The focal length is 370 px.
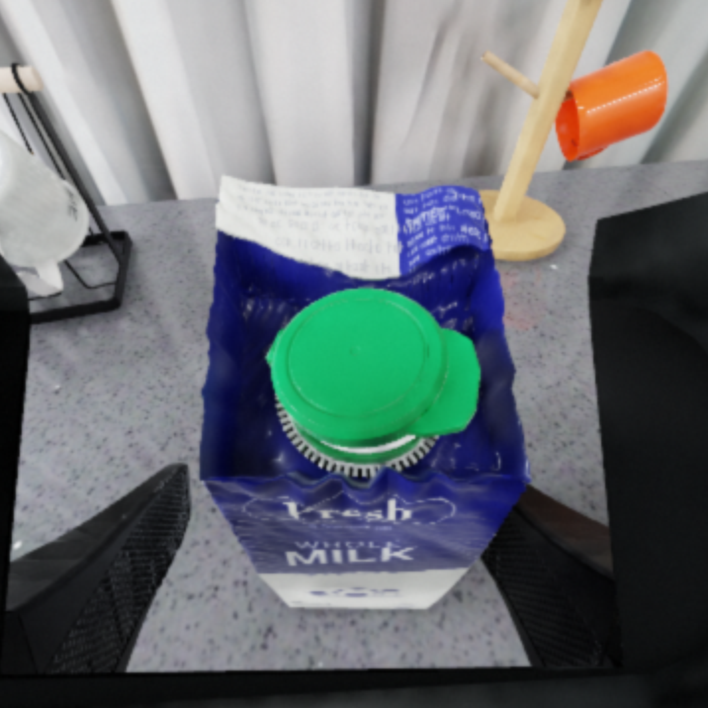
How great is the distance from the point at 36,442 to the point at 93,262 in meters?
0.218

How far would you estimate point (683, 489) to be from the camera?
0.025 m

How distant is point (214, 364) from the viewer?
0.230 feet

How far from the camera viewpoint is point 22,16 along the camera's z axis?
1.047 feet

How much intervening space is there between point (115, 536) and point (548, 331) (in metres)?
0.344

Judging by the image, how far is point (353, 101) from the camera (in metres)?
0.433

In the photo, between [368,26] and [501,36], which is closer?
[368,26]

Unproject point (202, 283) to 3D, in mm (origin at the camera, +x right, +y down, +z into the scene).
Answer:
(-157, -75, 361)

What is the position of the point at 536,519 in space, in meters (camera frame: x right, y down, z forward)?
(0.045, 0.040, 0.096)

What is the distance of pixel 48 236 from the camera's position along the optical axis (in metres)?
0.261

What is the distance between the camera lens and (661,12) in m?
0.427

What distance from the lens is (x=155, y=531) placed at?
107 mm

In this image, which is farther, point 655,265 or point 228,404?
point 228,404

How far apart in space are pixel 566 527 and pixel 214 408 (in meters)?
0.086

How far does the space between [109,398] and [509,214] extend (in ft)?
1.427

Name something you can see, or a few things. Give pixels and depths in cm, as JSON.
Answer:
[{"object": "orange mug", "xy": [637, 88], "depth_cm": 31.5}, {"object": "wooden mug tree", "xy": [540, 228], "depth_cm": 41.6}]

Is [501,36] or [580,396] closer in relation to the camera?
[580,396]

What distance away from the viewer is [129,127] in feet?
1.333
